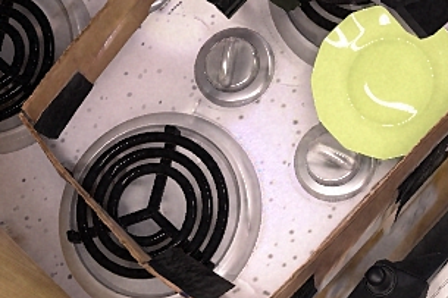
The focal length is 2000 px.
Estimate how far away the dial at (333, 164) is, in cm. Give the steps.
Physical size ~ 3.3 cm
Opposite edges: (308, 146), (352, 178)
Apparent size = sqrt((352 - 308)**2 + (178 - 146)**2) = 54 px
Distance from the camera = focal length * physical size / apparent size = 2000 * 3.3 / 54 = 122.2 cm
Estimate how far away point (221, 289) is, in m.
1.17
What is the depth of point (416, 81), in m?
1.20
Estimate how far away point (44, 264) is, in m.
1.25
